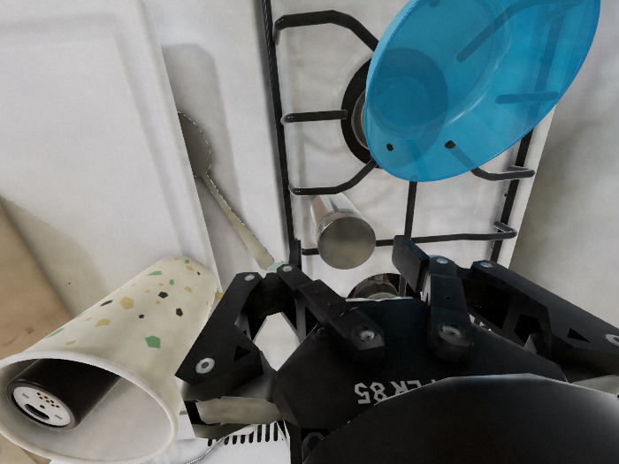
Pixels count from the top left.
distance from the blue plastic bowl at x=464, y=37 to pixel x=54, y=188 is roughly 12 inches
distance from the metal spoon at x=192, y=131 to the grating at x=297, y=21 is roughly 4 inches
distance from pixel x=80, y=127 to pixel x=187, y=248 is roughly 4 inches
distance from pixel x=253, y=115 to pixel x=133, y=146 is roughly 4 inches
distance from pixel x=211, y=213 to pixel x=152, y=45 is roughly 5 inches
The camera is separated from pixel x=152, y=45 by 6 inches.
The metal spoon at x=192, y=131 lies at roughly 8 inches from the camera.
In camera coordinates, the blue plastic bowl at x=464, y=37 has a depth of 6 inches.
